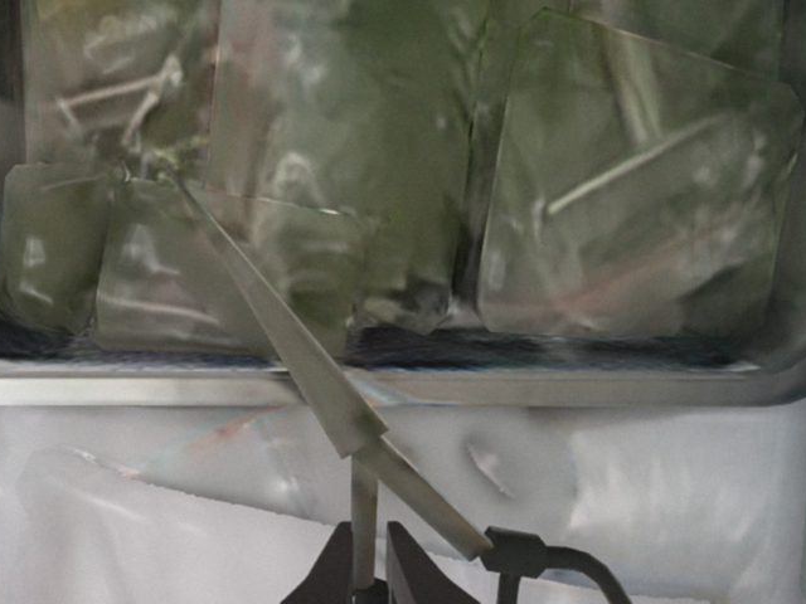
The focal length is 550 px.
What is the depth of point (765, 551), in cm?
19.6
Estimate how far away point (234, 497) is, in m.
0.191
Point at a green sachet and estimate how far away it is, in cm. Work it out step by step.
Position in the image: (640, 208)
Opposite edges: (617, 335), (666, 44)
Size in pixels = sqrt((666 - 617)**2 + (335 - 44)**2) = 295 px
Physical size ~ 9.0 cm
Distance = focal length * physical size / size in pixels = 550 * 9.0 / 295 = 16.8 cm
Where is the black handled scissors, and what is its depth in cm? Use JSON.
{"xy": [364, 433], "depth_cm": 11.8}
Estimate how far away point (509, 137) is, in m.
0.170
